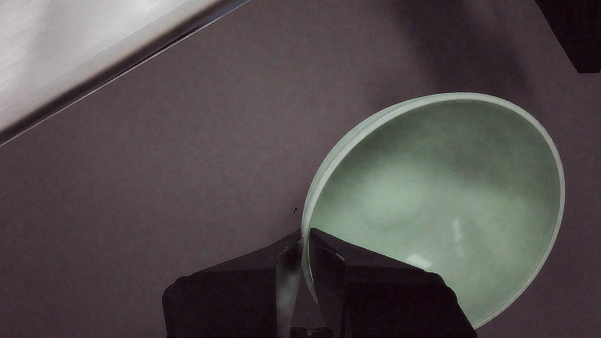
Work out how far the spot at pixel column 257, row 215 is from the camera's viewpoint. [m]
0.261
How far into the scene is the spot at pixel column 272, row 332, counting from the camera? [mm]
91
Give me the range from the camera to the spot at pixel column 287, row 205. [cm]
26.9
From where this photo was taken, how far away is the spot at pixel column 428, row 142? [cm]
19.7
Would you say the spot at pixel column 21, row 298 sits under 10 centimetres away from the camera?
No
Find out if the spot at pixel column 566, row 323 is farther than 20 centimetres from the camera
Yes
